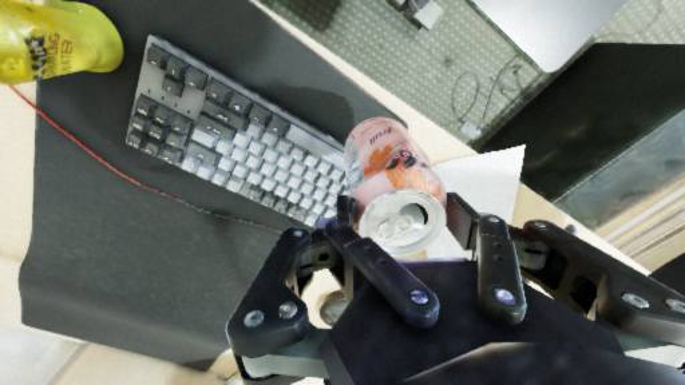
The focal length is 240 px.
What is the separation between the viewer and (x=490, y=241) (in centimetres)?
9.8

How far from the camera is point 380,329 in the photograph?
7.1 cm

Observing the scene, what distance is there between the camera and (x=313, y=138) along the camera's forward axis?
302 millimetres

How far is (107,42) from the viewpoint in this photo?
0.791 ft

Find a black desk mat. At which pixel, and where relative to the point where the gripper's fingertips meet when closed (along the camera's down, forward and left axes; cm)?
(88, 260), offset (11.6, 27.0, 49.7)

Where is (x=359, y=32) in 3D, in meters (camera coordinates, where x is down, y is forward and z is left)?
(-0.600, 0.914, -0.063)

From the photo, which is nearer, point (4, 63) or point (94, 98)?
point (4, 63)

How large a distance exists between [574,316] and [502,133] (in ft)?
4.065

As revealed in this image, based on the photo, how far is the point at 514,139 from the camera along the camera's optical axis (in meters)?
1.015

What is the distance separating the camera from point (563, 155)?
81.5cm

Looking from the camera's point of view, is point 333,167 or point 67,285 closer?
point 333,167

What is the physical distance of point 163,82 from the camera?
261 millimetres

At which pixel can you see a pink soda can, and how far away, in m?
[404, 226], 0.155 m

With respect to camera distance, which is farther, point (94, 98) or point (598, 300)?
point (94, 98)

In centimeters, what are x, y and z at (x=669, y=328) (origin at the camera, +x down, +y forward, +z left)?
(3.8, 6.8, -9.2)

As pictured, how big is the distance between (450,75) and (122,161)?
3.543 feet

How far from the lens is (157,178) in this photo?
1.168ft

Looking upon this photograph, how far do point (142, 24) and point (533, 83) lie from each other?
1278 millimetres

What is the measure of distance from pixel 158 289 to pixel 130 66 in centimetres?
41.4
